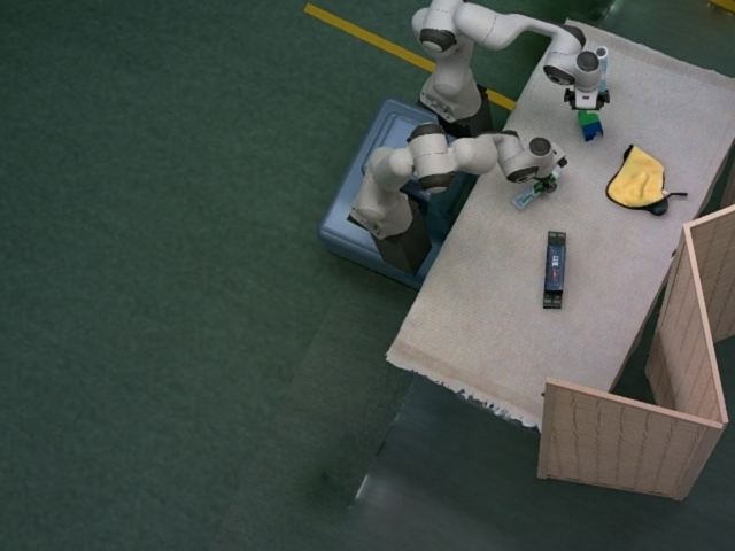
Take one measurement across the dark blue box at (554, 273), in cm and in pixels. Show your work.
Actual size: about 16.6 cm
Opposite edges: (553, 292), (557, 245)
Size in the image = sqrt((557 - 553)^2 + (292 - 245)^2) = 47 px
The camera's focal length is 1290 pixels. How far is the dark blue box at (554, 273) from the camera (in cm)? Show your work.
Distance from the camera = focal length * actual size / size in the image = 1290 * 16.6 / 47 = 455.6 cm
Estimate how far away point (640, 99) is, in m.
4.579
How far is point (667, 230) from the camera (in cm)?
442.8
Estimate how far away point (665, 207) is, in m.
4.429
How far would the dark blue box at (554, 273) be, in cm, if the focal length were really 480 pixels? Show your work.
Distance from the camera = focal length * actual size / size in the image = 480 * 16.6 / 47 = 169.5 cm
